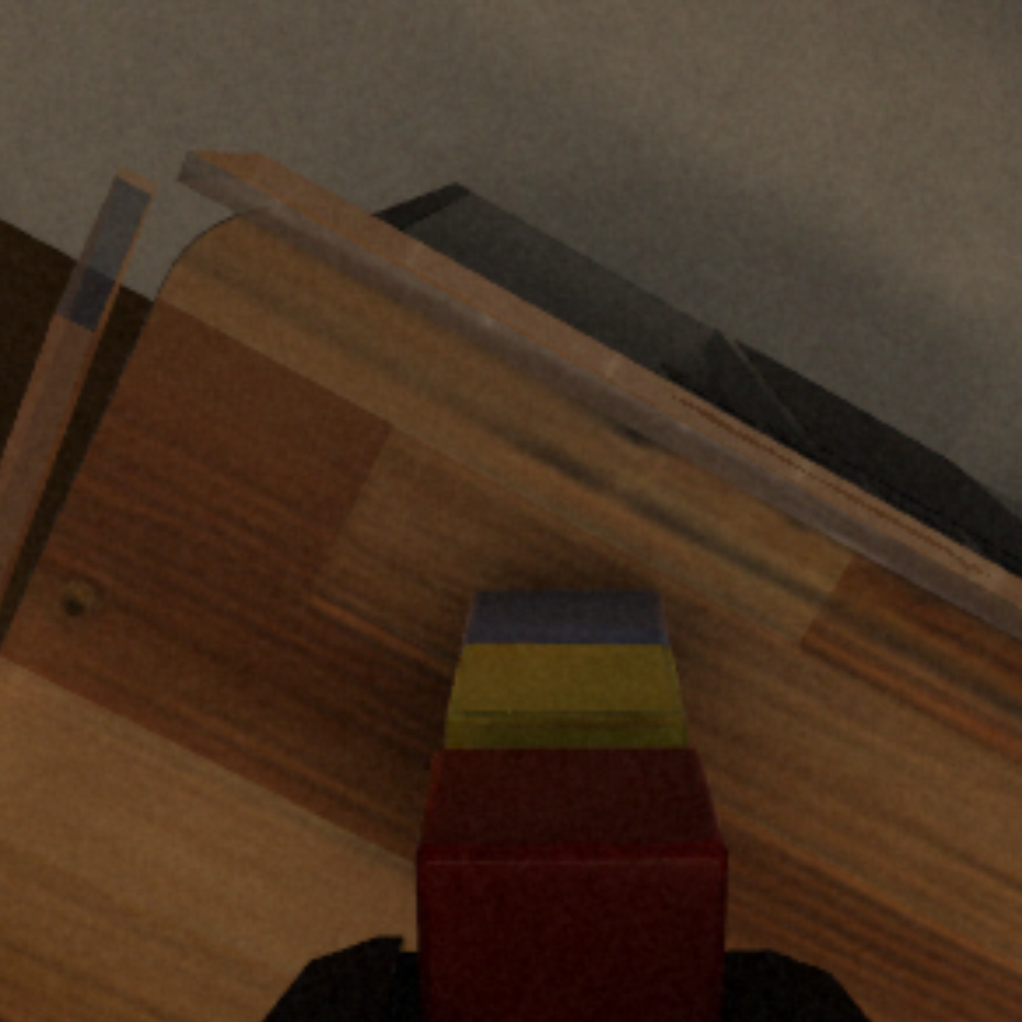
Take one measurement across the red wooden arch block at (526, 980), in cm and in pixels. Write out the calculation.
True size ≈ 2.9 cm
Edge pixels: (420, 980), (723, 980)
Apparent size = 723 − 420 = 303 px
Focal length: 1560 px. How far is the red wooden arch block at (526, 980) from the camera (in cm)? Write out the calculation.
Depth = focal length × true size ÷ apparent size = 1560 × 2.9 ÷ 303 = 14.9 cm
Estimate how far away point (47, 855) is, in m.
0.250
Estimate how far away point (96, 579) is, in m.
0.235
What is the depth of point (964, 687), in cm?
23.8
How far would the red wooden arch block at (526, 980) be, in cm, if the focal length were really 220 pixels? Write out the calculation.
Depth = focal length × true size ÷ apparent size = 220 × 2.9 ÷ 303 = 2.1 cm
